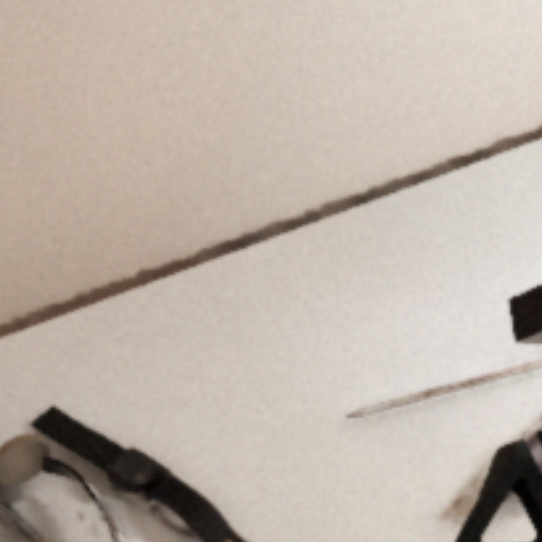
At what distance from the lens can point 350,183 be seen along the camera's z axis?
1.287m

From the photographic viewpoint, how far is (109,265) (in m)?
1.190

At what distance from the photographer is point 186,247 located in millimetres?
1225

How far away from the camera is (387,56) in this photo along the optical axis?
48.10 inches

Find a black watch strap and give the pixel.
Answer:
(223, 538)

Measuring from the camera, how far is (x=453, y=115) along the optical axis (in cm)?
130.6

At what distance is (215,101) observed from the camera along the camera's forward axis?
1150mm
